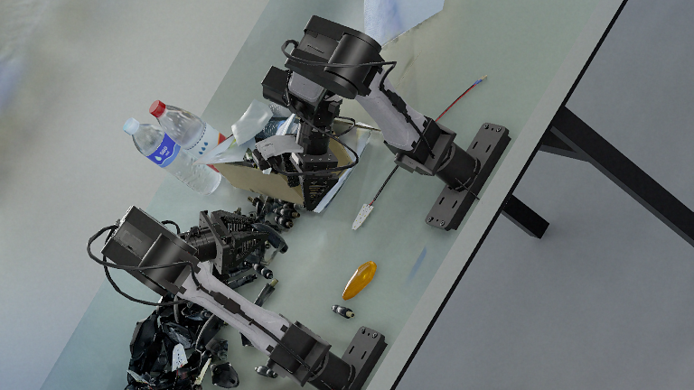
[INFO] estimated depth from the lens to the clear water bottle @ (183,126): 13.5 ft.
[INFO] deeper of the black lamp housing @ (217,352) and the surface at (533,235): The surface at (533,235).
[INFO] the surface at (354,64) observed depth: 10.9 ft.
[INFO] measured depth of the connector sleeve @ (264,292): 12.7 ft.
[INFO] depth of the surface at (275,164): 11.9 ft.
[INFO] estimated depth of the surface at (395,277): 11.9 ft.
